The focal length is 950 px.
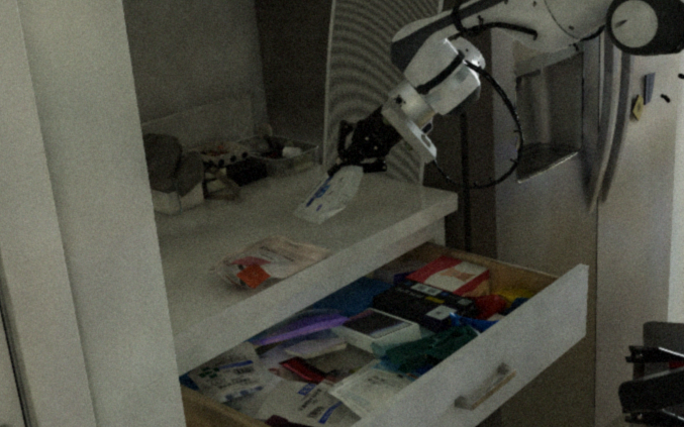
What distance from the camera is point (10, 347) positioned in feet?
3.956

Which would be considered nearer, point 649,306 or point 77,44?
point 77,44

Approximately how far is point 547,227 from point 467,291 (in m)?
0.340

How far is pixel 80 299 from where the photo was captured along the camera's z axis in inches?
49.96

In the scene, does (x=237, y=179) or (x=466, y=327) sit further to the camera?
(x=237, y=179)

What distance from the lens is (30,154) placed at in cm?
115.7

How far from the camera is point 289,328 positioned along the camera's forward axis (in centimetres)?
177.8

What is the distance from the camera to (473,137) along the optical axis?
6.566 feet

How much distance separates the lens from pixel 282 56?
231.5cm

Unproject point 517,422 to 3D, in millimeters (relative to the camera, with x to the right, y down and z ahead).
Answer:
(421, 500, 2255)

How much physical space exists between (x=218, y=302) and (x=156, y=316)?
25.0 centimetres

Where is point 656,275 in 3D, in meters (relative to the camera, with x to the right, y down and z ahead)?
(0.899, 0.176, 2.694)

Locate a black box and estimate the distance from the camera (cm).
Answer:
(400, 297), 187.5 cm

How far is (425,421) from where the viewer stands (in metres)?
1.510

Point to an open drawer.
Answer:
[466,372]

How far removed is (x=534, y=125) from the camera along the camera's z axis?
2.292 metres

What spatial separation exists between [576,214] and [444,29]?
0.843 metres

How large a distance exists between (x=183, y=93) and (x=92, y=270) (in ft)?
3.467

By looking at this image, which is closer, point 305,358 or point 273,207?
point 305,358
